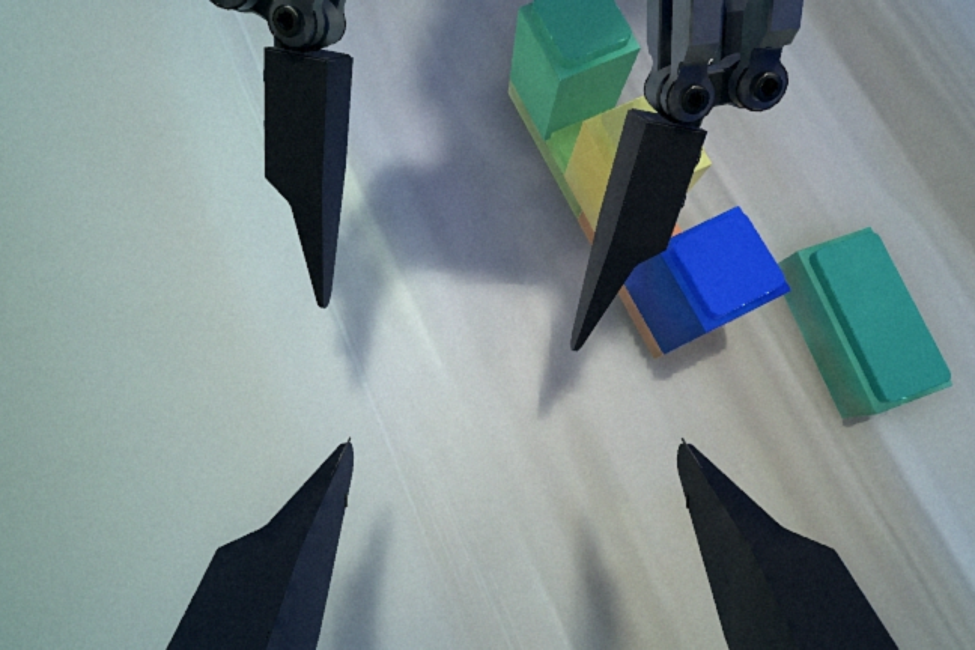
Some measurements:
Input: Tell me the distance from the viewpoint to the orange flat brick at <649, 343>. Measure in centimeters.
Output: roughly 22.0 centimeters
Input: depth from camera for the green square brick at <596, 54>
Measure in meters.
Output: roughly 0.194 meters
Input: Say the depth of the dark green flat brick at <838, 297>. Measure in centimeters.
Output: roughly 20.6 centimeters
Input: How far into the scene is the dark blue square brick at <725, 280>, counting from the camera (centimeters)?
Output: roughly 17.4 centimeters
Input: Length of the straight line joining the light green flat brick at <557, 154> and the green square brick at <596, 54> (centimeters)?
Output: roughly 4.3 centimeters
